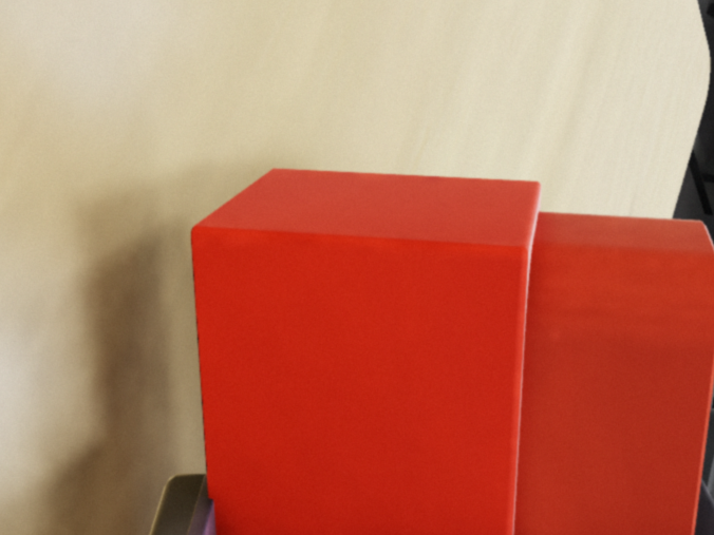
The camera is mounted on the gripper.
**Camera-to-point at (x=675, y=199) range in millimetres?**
Measured from the camera, the point at (x=675, y=199) is 389 millimeters away.

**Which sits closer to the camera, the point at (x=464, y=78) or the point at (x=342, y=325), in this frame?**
Depth-wise, of the point at (x=464, y=78) and the point at (x=342, y=325), the nearer is the point at (x=342, y=325).

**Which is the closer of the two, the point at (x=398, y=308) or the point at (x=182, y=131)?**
From the camera's viewpoint, the closer of the point at (x=398, y=308) and the point at (x=182, y=131) is the point at (x=398, y=308).

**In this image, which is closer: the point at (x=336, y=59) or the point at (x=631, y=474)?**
In this photo, of the point at (x=336, y=59) and the point at (x=631, y=474), the one closer to the camera is the point at (x=631, y=474).

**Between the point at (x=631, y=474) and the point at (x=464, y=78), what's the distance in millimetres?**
The distance from the point at (x=631, y=474) to the point at (x=464, y=78) is 127 millimeters.

